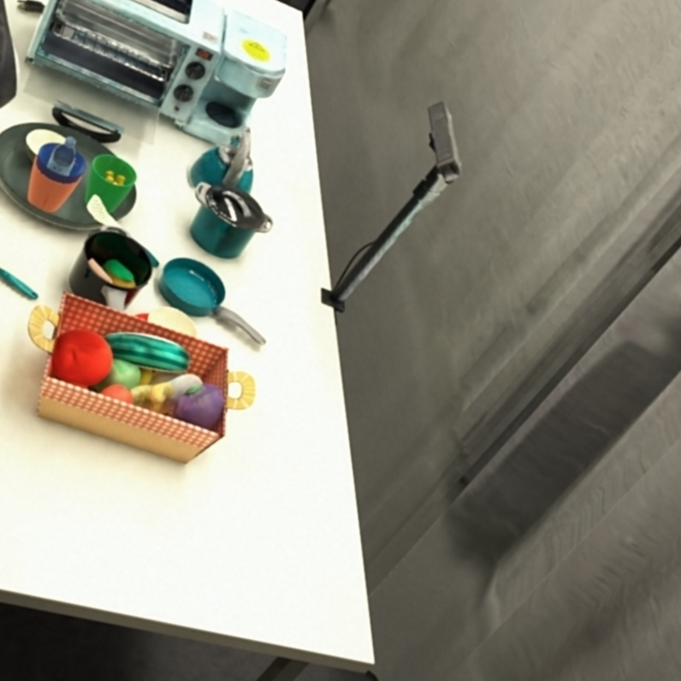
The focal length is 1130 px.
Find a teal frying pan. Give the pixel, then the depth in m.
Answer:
[185,284], 1.904 m

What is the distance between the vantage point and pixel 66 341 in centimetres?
155.1

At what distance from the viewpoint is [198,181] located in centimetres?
209.5

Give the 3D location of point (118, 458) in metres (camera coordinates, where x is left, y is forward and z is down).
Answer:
(0.309, 1.586, 0.165)

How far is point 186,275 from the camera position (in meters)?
1.921

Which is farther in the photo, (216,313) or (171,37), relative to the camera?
(171,37)

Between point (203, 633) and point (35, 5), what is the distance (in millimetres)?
1357

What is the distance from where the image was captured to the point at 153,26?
2051 mm

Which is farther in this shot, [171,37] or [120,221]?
[171,37]

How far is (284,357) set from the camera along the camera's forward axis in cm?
190.8

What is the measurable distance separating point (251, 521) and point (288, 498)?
3.42 inches

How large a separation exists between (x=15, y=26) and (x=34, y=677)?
49.12 inches

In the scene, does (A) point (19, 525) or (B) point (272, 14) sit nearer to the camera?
(A) point (19, 525)

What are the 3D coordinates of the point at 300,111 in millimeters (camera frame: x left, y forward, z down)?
(89, 2505, -509)

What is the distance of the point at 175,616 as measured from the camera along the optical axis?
4.786 ft

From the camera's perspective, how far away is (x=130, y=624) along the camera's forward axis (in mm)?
1444

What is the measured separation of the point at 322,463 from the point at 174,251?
466 mm

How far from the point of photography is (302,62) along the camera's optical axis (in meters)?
2.672
